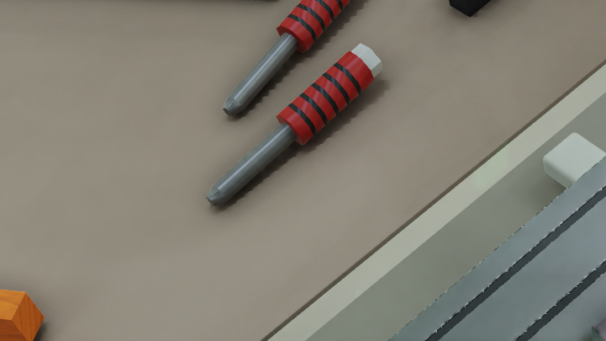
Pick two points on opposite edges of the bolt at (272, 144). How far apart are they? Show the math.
Physical size ≈ 8.5 cm
Edges: (209, 202), (374, 53)
Size in the image = √((374 − 209)² + (202 − 53)²) = 222 px
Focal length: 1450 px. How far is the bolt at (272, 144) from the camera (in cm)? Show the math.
Distance = focal length × physical size ÷ size in the image = 1450 × 8.5 ÷ 222 = 55.5 cm
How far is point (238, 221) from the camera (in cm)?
53.9
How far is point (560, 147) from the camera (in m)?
1.64
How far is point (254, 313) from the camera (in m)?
0.51
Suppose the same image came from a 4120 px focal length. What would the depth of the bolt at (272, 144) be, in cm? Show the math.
Distance = focal length × physical size ÷ size in the image = 4120 × 8.5 ÷ 222 = 157.7 cm
